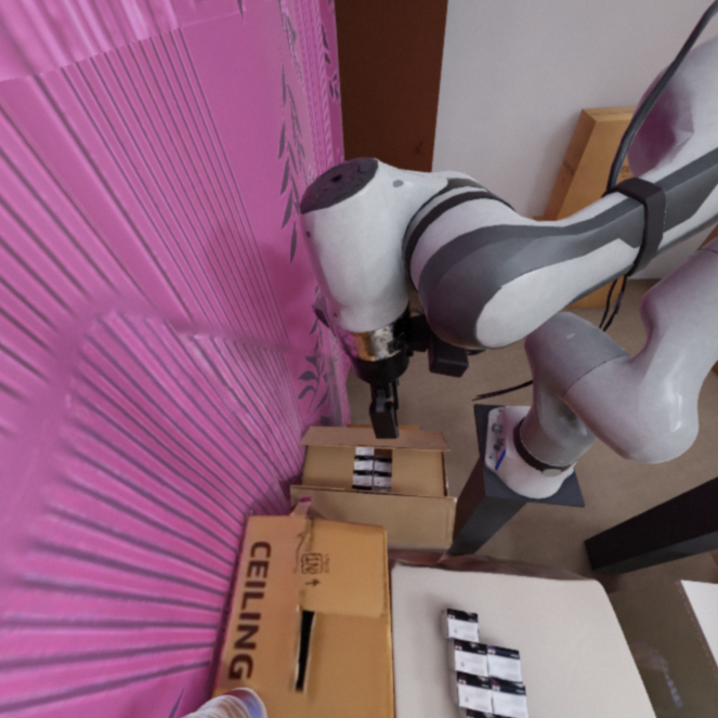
How much further from the camera does the surface at (639, 543) appear to be than the surface at (383, 356), in centimeters?
Answer:
82.2 cm
What is the distance between the camera and the surface at (683, 87), in centimeters?
Answer:
24.9 cm
Are the camera and the surface at (658, 148) separated by more than 60 cm? (yes/no)
Answer:
no
Quick one: depth of the surface at (259, 668), in centimeters?
Answer:
36.3 cm
How far away from the viewer does the surface at (402, 135) sit, in centimeters?
Answer:
191.3 cm
